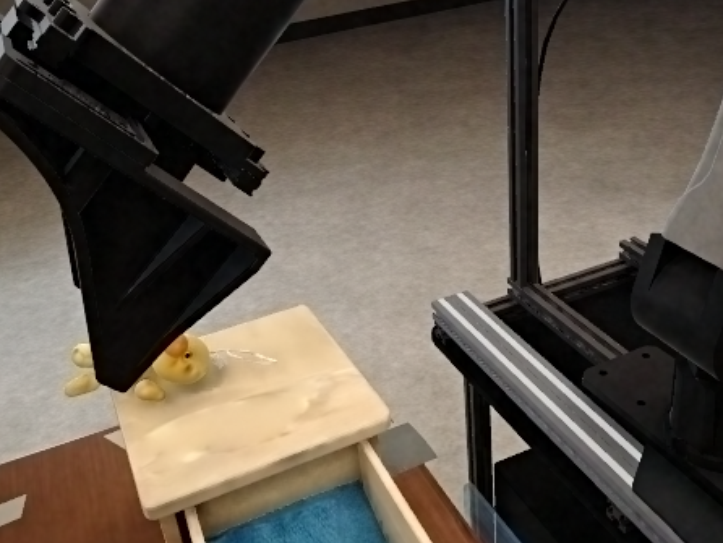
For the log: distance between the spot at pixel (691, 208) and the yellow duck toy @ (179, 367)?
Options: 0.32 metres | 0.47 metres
0.32 metres
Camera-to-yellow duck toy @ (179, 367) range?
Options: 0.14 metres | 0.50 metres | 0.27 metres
0.50 metres
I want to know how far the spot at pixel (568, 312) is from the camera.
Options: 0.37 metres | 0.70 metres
0.70 metres
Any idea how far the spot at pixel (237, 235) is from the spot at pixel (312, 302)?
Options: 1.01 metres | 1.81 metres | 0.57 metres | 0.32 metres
1.81 metres
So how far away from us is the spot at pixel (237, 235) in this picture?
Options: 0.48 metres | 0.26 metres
0.26 metres
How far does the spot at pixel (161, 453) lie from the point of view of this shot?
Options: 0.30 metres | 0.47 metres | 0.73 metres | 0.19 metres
0.47 metres
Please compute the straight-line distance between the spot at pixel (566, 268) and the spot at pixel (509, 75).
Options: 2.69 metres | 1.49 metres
1.49 metres
